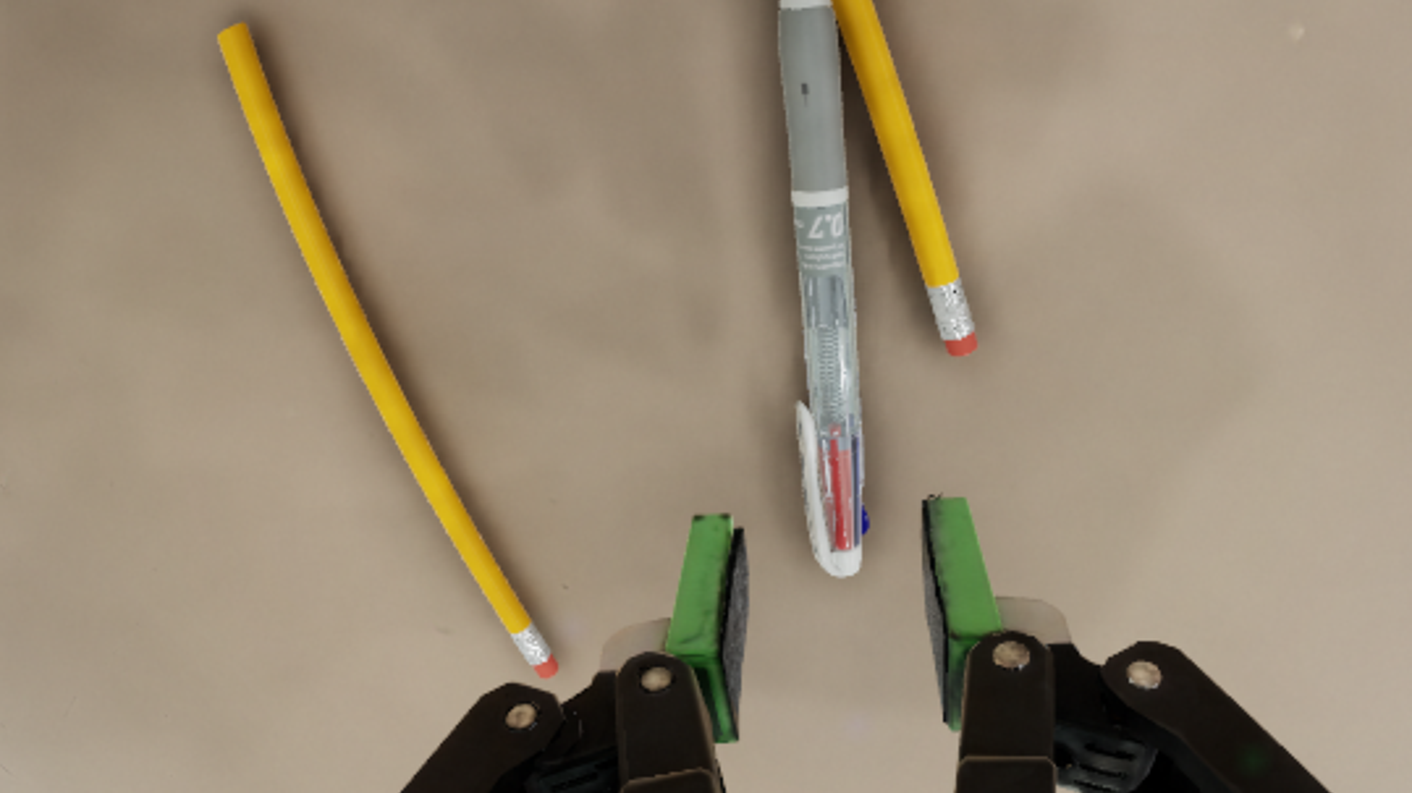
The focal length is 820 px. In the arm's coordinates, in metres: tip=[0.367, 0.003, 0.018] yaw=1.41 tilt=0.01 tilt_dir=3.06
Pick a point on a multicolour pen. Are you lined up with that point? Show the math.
Multicolour pen: at (816, 425)
Where the gripper would land: (830, 470)
Offset right in the picture ≈ -0.003 m
Offset up in the picture ≈ 0.011 m
Picture right, in the arm's axes = (cos(yaw), sin(yaw)) = (cos(1.41), sin(1.41)) = (0.160, 0.987)
Picture up, in the arm's axes = (-sin(yaw), cos(yaw)) = (-0.987, 0.160)
Move = offset right * picture right + offset up * picture up = -0.003 * (0.160, 0.987) + 0.011 * (-0.987, 0.160) = (-0.011, -0.001) m
Goal = tip + move = (0.367, 0.003) + (-0.011, -0.001) = (0.356, 0.002) m
Length of the move = sqrt((-0.011)^2 + (-0.001)^2) = 0.011 m
Lined up (within 0.02 m)? 0.011 < 0.02, so yes
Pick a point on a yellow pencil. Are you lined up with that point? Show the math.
Yellow pencil: at (396, 422)
Where the gripper would land: (830, 470)
Offset right in the picture ≈ -0.100 m
Offset up in the picture ≈ 0.018 m
Picture right, in the arm's axes = (cos(yaw), sin(yaw)) = (cos(1.41), sin(1.41)) = (0.160, 0.987)
Picture up, in the arm's axes = (-sin(yaw), cos(yaw)) = (-0.987, 0.160)
Move = offset right * picture right + offset up * picture up = -0.100 * (0.160, 0.987) + 0.018 * (-0.987, 0.160) = (-0.034, -0.096) m
Goal = tip + move = (0.367, 0.003) + (-0.034, -0.096) = (0.333, -0.093) m
Length of the move = sqrt((-0.034)^2 + (-0.096)^2) = 0.102 m
Lined up (within 0.02 m)? 0.102 >= 0.02, so no
